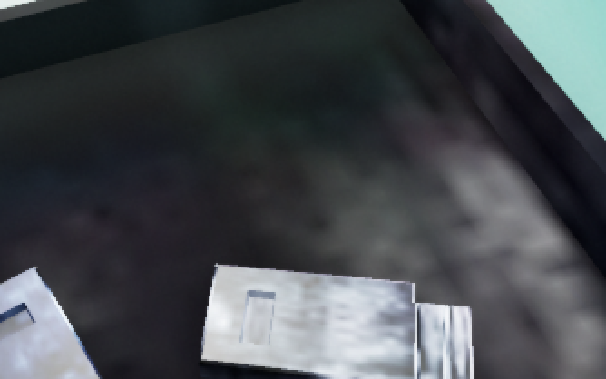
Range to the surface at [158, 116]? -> 0.163 m, roughly.
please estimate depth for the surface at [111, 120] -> The depth is 0.162 m.
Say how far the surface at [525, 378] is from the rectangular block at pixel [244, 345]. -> approx 0.045 m
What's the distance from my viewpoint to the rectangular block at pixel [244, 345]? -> Around 0.123 m.
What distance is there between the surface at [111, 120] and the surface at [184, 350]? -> I get 0.057 m.
